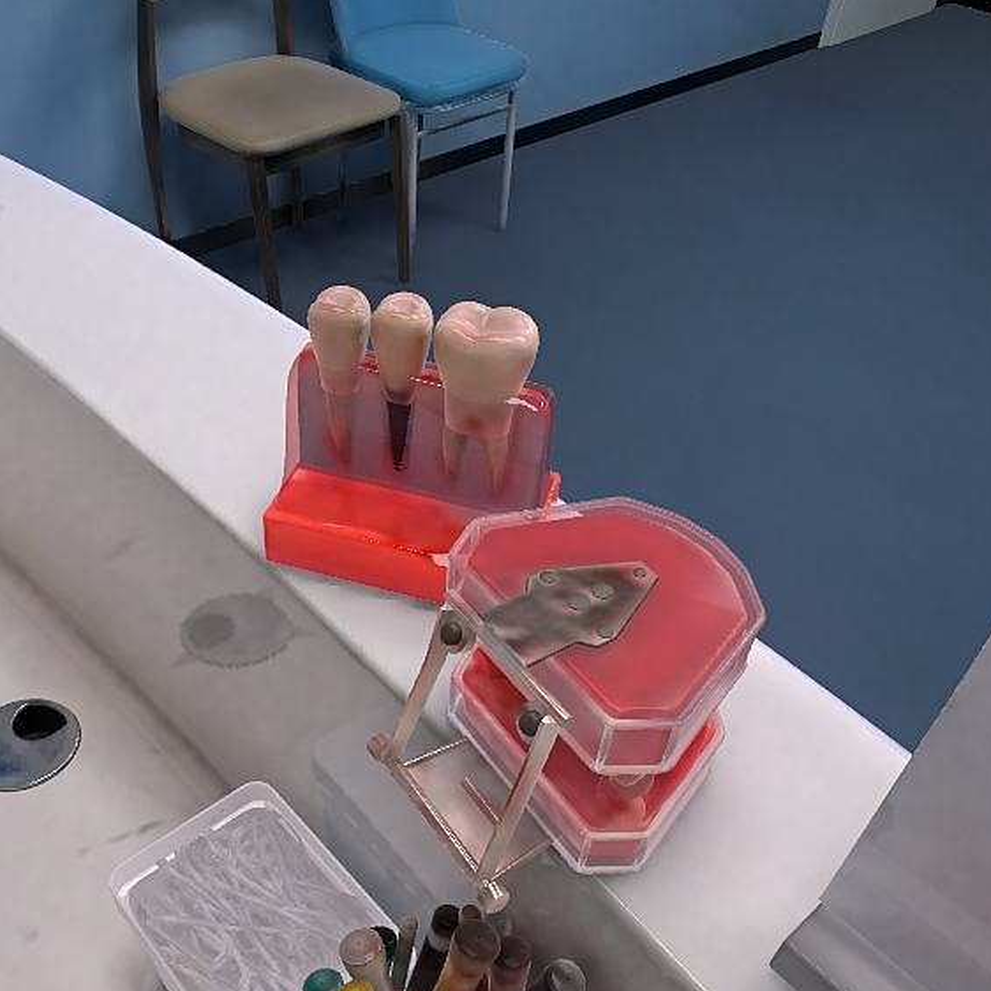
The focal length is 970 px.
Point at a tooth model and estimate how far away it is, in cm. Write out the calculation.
Pixel: (469, 443)
Edges: (395, 592), (445, 312)
Apparent size = √((445 - 395)² + (592 - 312)²) = 284 px
True size ≈ 9.1 cm
Depth = focal length × true size / apparent size = 970 × 9.1 / 284 = 31.1 cm
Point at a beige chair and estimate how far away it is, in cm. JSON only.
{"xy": [265, 141], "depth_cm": 194.7}
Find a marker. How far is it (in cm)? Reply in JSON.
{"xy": [362, 958], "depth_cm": 27.8}
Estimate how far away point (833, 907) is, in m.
0.23
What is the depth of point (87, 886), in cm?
45.8
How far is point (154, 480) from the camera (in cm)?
37.7
